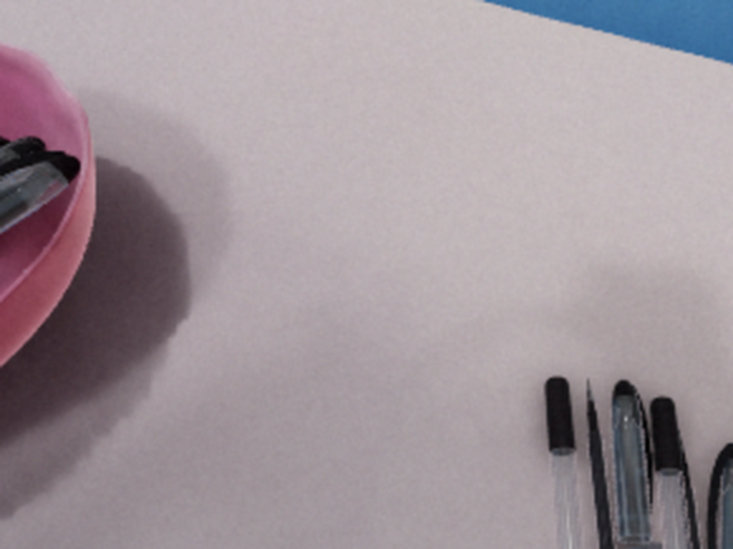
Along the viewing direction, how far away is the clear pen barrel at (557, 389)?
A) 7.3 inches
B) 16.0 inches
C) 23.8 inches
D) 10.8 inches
A
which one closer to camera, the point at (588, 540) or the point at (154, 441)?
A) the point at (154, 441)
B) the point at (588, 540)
B
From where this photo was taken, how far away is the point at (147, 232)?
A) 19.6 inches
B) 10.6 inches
B
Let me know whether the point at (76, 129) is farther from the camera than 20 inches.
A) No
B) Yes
A
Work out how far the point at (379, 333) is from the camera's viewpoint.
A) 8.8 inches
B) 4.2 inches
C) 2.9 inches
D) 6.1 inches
A
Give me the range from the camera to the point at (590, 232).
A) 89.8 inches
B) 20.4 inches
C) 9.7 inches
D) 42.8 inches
C
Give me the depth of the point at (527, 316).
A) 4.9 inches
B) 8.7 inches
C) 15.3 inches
B
